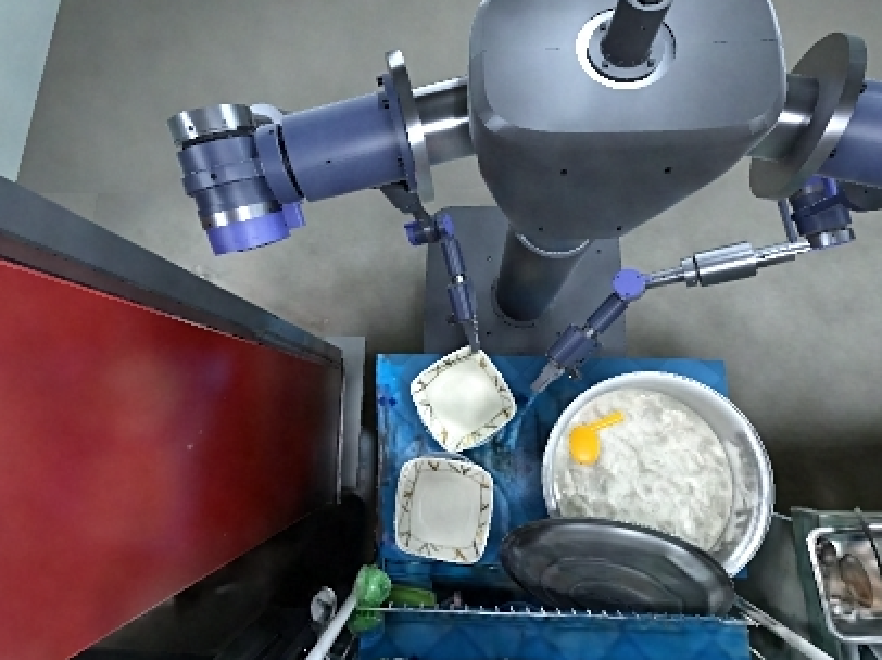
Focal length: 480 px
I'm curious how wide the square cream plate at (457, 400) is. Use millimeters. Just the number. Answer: 219
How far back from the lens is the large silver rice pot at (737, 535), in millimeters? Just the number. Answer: 963
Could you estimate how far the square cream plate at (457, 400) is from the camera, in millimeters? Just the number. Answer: 1200
